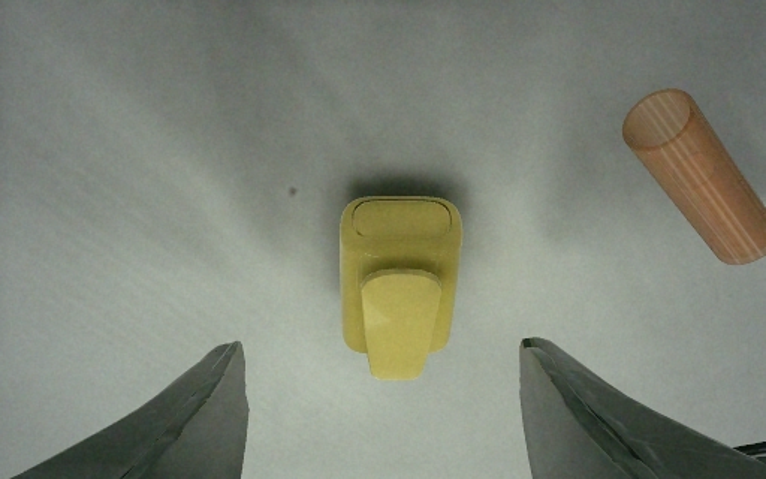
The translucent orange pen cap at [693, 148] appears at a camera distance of 12.4cm.
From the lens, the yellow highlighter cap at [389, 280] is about 14.2cm away.
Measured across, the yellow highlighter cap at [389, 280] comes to 2.3cm.
